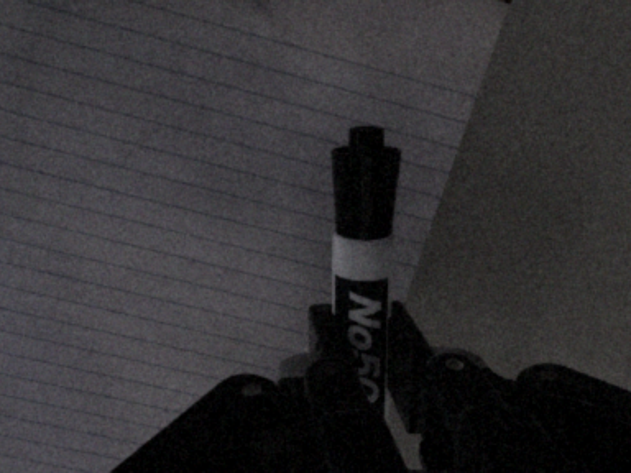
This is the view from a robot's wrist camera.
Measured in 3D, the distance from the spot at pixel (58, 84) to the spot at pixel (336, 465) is 0.149 metres.
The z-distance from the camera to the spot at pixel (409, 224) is 0.198 metres.
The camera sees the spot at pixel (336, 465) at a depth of 0.089 metres.
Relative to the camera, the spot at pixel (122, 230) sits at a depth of 0.190 metres.
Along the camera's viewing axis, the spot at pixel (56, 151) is 0.181 metres out.
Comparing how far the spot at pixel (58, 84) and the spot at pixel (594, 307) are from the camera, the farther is the spot at pixel (594, 307).
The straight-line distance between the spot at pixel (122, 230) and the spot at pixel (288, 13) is 0.091 metres.
